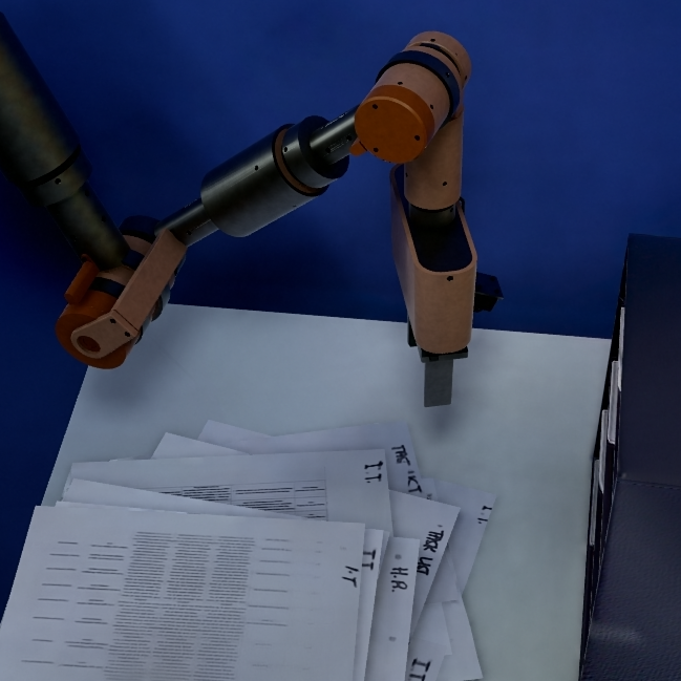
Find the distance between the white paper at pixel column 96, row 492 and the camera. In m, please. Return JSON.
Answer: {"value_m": 1.34}
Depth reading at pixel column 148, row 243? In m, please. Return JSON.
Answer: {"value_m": 1.28}
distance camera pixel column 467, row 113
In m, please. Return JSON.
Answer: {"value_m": 1.40}
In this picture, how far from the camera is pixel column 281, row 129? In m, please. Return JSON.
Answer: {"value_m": 1.18}
